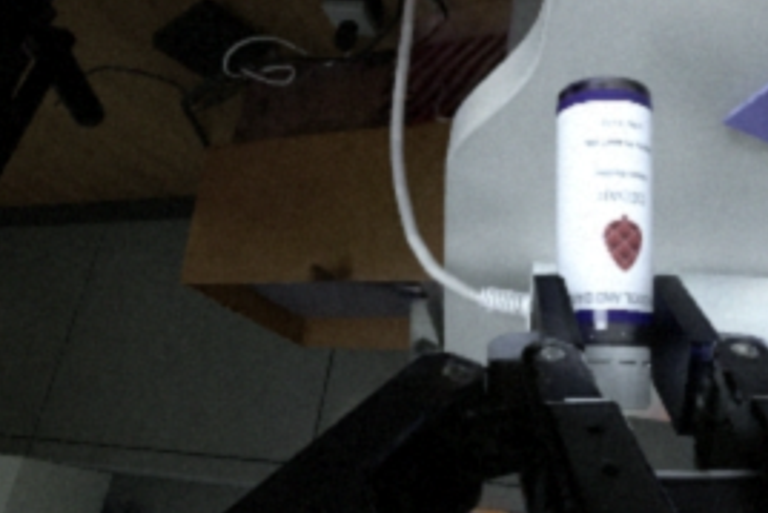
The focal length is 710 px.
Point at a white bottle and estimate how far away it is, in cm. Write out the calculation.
Position in the image: (623, 133)
Endpoints: (604, 78), (604, 346)
Size in the image = 346 - 78 = 268 px
Physical size ≈ 6.3 cm
Distance from the camera = focal length × physical size / size in the image = 710 × 6.3 / 268 = 16.7 cm
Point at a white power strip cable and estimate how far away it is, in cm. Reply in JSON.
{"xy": [408, 219], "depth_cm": 42.2}
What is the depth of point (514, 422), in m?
0.12
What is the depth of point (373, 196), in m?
1.22
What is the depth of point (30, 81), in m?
0.43
